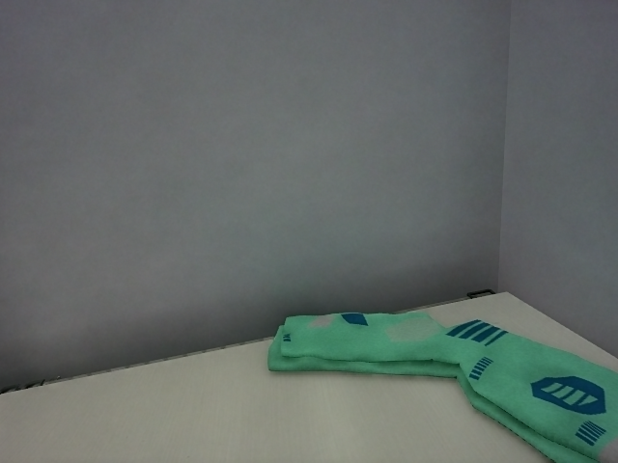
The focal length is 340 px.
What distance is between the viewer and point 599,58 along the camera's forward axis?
1.031ft

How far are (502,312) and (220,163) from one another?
0.396m

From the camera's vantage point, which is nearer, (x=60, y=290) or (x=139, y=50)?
(x=139, y=50)

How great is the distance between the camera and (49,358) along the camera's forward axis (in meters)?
0.462

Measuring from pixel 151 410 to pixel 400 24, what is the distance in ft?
1.653

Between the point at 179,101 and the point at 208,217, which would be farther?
the point at 208,217

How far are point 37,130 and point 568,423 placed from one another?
575 mm

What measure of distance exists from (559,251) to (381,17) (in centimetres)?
33.9

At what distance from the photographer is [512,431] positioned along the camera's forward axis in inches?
10.44

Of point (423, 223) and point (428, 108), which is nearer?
point (428, 108)

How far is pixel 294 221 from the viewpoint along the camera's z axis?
1.480 ft

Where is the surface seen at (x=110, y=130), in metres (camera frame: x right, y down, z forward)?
(-0.230, -0.117, 0.396)

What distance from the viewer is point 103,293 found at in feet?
1.467

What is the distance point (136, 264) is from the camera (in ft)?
1.450

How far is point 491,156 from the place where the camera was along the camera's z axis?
1.503 feet

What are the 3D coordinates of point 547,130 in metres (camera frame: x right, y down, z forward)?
(0.268, -0.113, 0.383)

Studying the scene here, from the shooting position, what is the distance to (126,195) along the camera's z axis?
0.418m
